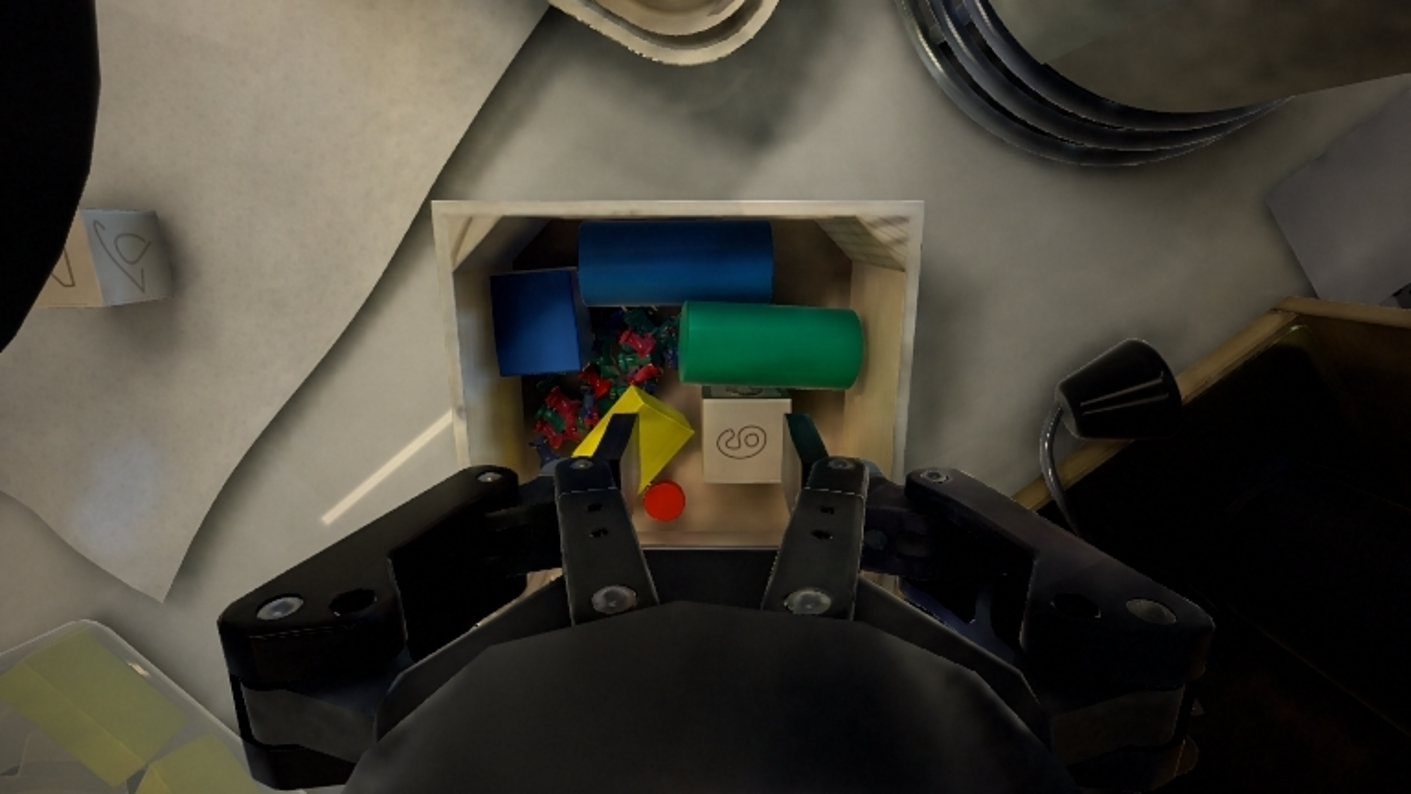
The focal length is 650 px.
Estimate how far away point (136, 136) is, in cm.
22.1
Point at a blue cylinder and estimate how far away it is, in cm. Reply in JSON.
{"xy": [629, 278], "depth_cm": 20.3}
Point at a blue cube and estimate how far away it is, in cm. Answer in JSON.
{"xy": [542, 298], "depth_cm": 20.7}
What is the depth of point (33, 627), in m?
0.269
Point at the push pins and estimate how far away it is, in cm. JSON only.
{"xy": [642, 337], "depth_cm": 23.2}
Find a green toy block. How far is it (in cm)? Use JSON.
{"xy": [811, 353], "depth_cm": 20.6}
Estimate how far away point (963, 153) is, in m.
0.230
